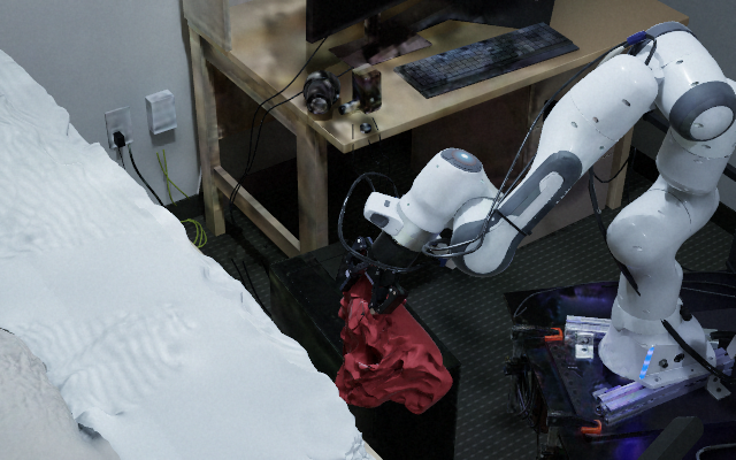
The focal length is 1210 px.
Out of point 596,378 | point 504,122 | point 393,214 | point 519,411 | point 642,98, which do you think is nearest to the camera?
point 642,98

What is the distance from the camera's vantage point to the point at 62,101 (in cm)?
350.6

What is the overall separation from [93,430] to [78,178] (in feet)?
2.12

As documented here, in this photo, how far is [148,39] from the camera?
356.9 cm

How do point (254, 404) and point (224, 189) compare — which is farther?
point (224, 189)

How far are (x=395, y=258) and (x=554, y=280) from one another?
1.83 metres

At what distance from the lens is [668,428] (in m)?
1.66

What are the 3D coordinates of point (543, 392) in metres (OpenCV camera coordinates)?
(0.340, 0.316, 2.356)

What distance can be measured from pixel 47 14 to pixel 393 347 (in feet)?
5.70

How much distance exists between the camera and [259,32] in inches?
135.69

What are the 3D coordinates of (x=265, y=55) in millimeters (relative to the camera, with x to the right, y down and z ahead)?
(-283, -479, 3341)

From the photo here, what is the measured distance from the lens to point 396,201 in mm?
2050

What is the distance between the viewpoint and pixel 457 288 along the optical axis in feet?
12.32

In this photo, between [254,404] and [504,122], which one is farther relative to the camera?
[504,122]

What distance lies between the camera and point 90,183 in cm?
216.8

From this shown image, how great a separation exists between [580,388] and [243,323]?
0.78m

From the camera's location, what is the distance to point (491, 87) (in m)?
3.22
